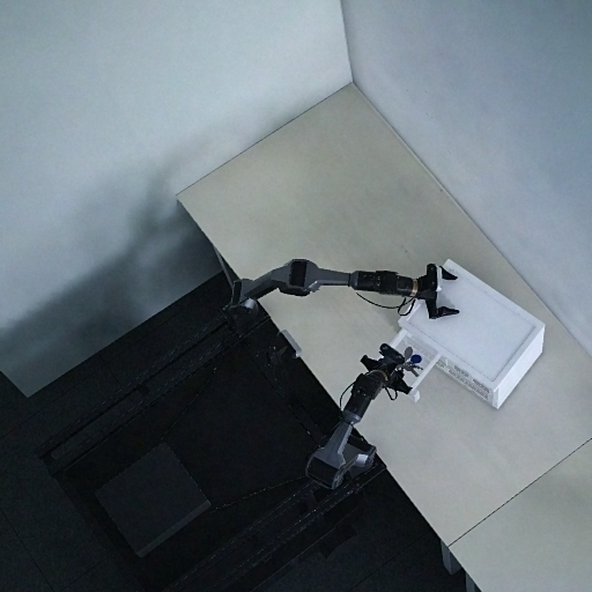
What's the camera's distance to pixel (64, 187)?

around 4.40 m

In the actual world, pixel (64, 187) is how far from pixel (475, 339)?

around 1.28 m

Let me know the depth of pixel (459, 428).

around 4.46 m

